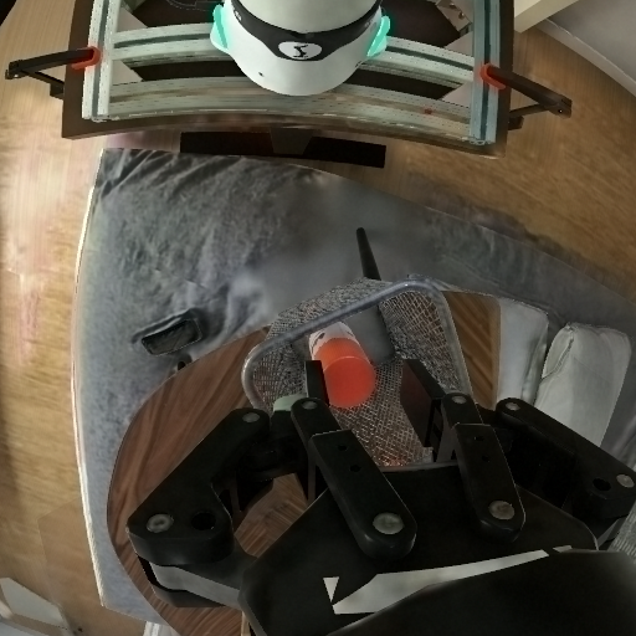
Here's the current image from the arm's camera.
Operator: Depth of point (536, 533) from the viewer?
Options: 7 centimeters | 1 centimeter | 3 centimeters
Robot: 7 centimeters
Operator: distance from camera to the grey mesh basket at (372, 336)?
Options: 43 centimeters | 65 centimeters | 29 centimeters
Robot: 29 centimeters
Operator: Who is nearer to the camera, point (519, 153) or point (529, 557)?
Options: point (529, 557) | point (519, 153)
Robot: point (529, 557)
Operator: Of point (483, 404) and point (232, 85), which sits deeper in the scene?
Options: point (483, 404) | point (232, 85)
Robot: point (232, 85)
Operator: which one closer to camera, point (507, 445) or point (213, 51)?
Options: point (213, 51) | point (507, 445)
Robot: point (507, 445)
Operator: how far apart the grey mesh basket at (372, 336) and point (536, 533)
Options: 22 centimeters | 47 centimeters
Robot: 22 centimeters
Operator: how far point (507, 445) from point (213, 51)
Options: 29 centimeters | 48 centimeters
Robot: 48 centimeters
